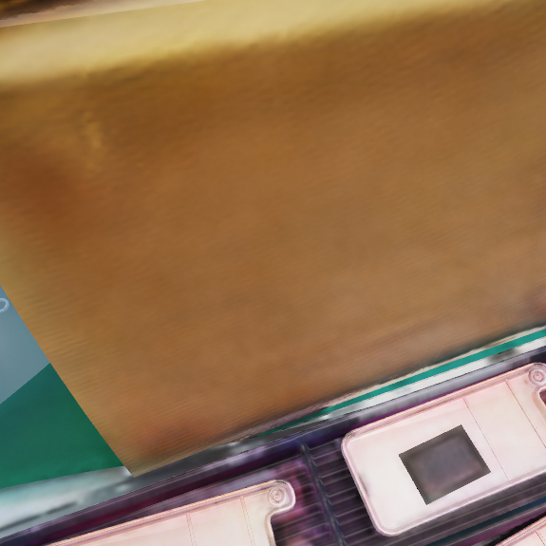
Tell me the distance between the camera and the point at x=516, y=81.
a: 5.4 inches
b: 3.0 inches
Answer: a
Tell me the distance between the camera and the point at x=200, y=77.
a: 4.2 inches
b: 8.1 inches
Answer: a
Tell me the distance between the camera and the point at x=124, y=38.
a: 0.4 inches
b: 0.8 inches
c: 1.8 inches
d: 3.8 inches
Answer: d
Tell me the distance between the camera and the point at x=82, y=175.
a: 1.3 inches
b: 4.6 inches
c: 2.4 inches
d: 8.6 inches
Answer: b
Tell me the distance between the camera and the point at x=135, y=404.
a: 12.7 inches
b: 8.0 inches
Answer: b
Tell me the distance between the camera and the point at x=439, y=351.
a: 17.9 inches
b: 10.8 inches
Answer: b
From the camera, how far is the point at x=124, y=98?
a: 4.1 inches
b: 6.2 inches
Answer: a
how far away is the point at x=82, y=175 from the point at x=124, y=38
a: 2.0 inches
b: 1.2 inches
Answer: b
